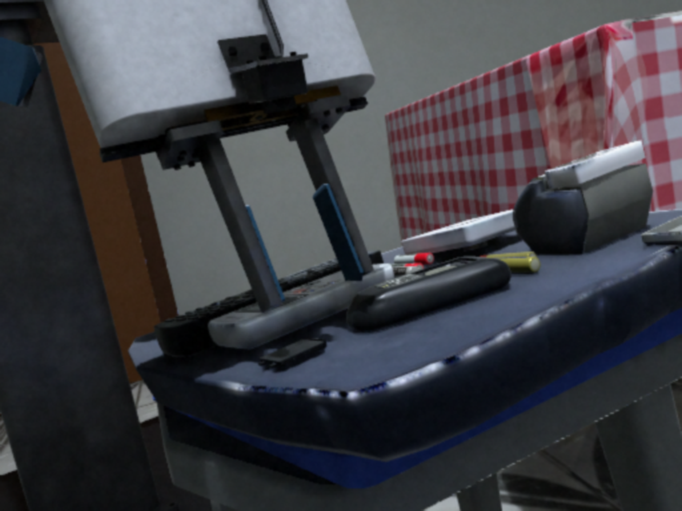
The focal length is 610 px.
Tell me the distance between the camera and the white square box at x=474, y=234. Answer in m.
The camera is 0.47 meters from the white square box at x=474, y=234.
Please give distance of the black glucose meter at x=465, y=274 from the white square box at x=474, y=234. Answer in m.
Roughly 0.13 meters in a straight line.
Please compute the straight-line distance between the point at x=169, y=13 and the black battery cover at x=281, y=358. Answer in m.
roughly 0.18 meters
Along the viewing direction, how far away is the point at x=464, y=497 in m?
Roughly 0.68 meters from the viewpoint.
